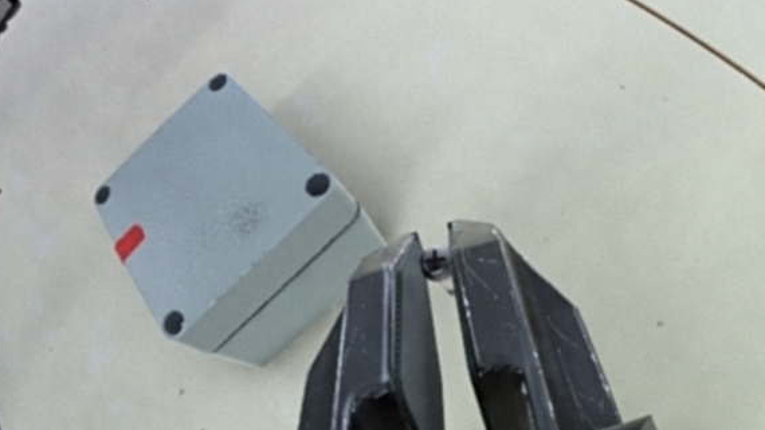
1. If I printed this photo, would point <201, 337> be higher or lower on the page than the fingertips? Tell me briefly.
Point <201, 337> is lower in the photo.
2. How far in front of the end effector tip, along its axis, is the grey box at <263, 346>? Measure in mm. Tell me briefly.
About 47 millimetres, forward only.
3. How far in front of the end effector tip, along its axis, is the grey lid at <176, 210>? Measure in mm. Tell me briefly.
About 56 millimetres, forward only.
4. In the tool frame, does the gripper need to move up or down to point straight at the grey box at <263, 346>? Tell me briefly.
It's down.
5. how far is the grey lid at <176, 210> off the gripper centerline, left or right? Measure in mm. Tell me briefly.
Approximately 82 millimetres left.
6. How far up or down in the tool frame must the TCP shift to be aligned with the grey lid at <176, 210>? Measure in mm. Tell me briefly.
The gripper should go 28 millimetres down.
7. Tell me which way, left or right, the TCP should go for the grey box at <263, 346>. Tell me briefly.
Confirmed: left.
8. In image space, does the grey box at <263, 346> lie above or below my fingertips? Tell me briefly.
The grey box at <263, 346> appears below the fingertips in the picture.
